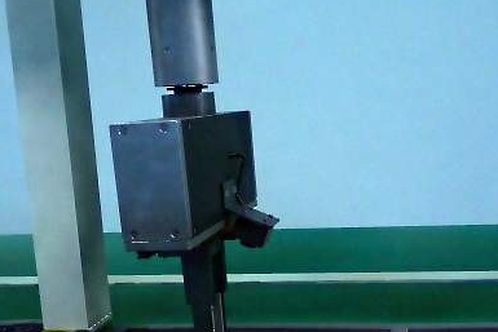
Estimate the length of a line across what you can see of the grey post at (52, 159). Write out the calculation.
Real size ≈ 5.4 cm
Edges: (24, 163), (95, 155)
Size in the image = √((95 - 24)² + (163 - 155)²) = 71 px
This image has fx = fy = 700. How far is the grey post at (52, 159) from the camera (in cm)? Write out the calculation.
Depth = focal length × real size / size in the image = 700 × 5.4 / 71 = 53.2 cm
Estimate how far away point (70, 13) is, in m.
0.520
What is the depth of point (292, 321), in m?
0.690
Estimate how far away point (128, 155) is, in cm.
41.1
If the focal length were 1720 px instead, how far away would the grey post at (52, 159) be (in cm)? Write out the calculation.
Depth = focal length × real size / size in the image = 1720 × 5.4 / 71 = 130.8 cm
